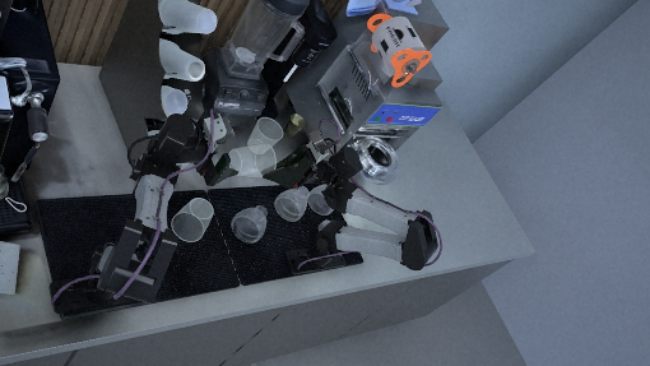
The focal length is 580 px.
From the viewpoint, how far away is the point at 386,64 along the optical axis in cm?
162.0

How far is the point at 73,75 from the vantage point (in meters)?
1.619

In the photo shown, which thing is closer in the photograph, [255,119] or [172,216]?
[172,216]

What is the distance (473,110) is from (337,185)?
174.1 centimetres

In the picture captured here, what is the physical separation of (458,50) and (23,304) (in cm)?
193.0

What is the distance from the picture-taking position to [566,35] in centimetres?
275.0

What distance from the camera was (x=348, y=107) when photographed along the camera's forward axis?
5.926 ft

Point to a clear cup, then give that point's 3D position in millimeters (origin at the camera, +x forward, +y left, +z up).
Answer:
(258, 158), at (1405, 161, 58)

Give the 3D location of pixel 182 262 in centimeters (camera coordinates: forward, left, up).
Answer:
(146.1, 35.6, -19.8)

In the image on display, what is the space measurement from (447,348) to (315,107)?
1.645 metres

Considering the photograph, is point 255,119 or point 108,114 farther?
point 255,119

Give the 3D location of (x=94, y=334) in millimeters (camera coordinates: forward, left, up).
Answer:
(1251, 493, -325)

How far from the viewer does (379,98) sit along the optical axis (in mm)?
1706

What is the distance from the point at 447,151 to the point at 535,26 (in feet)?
2.271

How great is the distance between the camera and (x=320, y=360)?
250.8 cm

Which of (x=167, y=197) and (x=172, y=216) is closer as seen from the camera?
(x=167, y=197)

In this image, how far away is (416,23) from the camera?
173.7 centimetres

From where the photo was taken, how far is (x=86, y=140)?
1.520 metres
